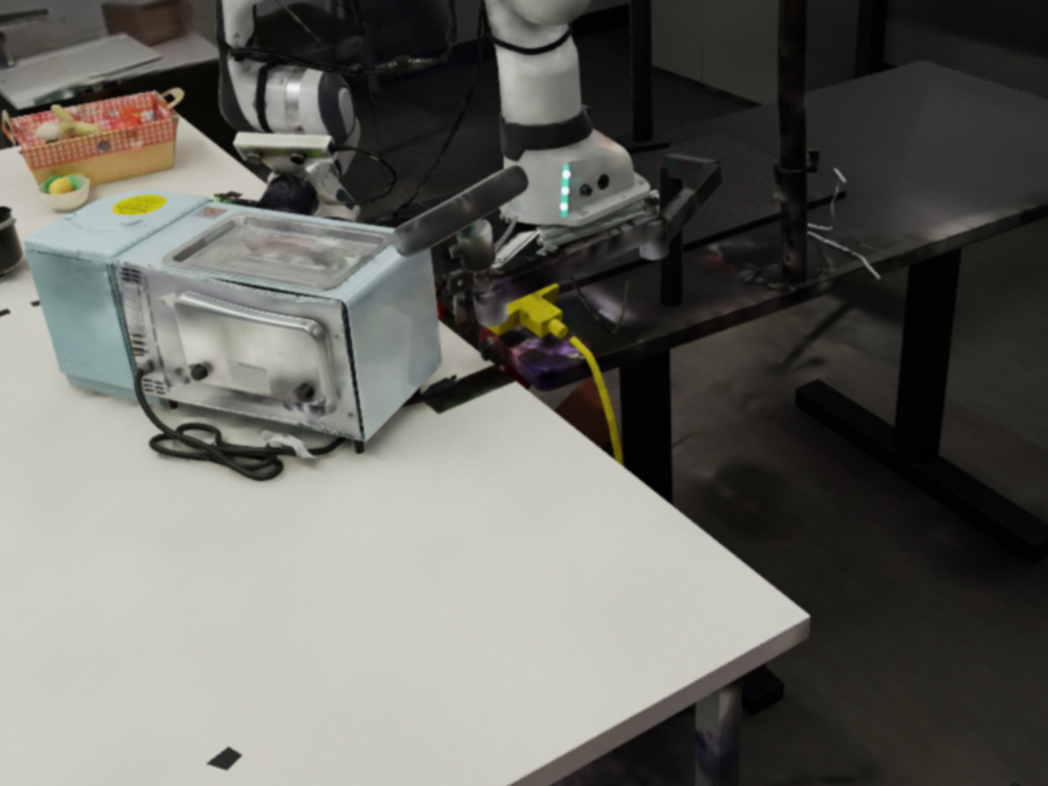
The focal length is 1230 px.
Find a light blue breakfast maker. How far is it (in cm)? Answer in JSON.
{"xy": [308, 348], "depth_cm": 129.9}
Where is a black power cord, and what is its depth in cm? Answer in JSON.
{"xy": [263, 453], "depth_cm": 135.3}
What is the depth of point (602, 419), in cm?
264.4
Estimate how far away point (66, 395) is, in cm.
152.5
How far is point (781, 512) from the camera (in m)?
2.459
